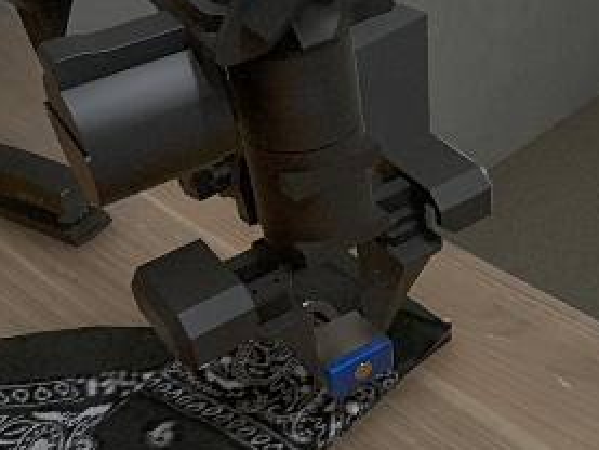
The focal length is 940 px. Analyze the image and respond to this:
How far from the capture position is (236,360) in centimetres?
59.3

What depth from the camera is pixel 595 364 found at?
1.876 ft

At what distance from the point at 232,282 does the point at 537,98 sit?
1.991 m

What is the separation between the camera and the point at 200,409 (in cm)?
56.2

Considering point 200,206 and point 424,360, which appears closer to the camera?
point 424,360

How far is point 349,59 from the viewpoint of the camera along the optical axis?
41.4 cm

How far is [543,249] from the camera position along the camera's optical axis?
79.23 inches

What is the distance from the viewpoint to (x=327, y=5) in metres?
0.404

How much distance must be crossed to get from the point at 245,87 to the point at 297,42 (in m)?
0.032

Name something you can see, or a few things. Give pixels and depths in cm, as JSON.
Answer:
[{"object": "padlock", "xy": [368, 351], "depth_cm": 52.1}]

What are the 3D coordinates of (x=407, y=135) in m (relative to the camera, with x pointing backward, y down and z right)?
(-1.060, -0.101, 0.122)

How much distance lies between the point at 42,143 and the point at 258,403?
38.9 cm

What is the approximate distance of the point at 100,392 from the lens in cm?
59.1

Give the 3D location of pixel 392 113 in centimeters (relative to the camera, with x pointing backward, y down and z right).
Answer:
(-102.6, -12.1, 10.2)

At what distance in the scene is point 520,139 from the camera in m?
2.326

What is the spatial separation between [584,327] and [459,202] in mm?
174
